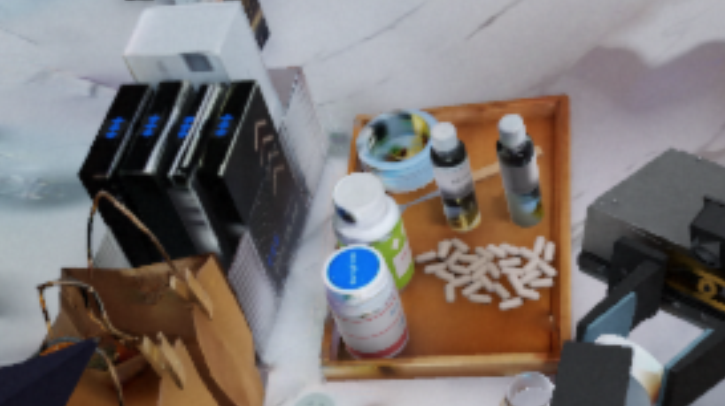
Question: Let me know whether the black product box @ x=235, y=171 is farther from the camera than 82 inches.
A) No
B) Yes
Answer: A

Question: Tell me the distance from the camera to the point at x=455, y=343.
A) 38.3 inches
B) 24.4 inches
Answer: A

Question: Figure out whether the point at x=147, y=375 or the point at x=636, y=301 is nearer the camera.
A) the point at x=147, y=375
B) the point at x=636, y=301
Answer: B

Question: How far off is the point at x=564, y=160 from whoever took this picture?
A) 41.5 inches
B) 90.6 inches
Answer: A

